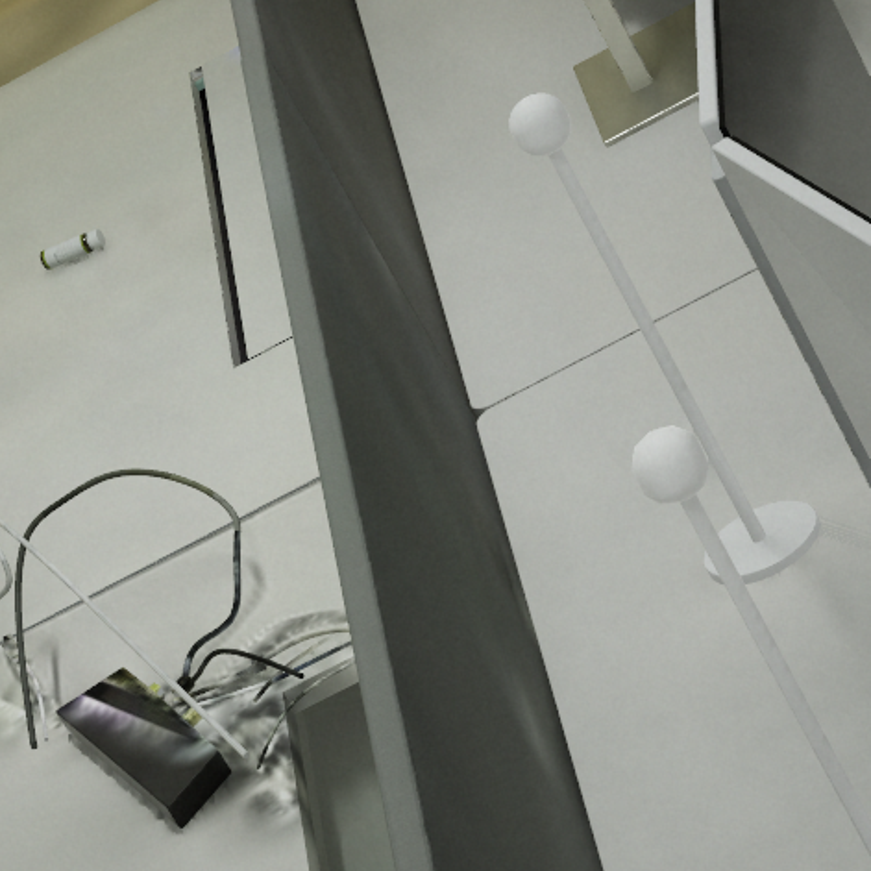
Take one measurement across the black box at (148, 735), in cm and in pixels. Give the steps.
Actual span ≈ 7.6 cm
Edges: (117, 772), (173, 708)
Apparent span = sqrt((173 - 117)^2 + (772 - 708)^2) = 85 px
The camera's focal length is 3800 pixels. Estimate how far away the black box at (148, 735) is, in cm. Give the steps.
Distance = focal length * actual span / apparent span = 3800 * 7.6 / 85 = 339.8 cm
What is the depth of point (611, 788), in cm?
291.8
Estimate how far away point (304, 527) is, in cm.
356.3
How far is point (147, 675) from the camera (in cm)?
347.8
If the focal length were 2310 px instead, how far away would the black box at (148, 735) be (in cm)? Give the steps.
Distance = focal length * actual span / apparent span = 2310 * 7.6 / 85 = 206.5 cm
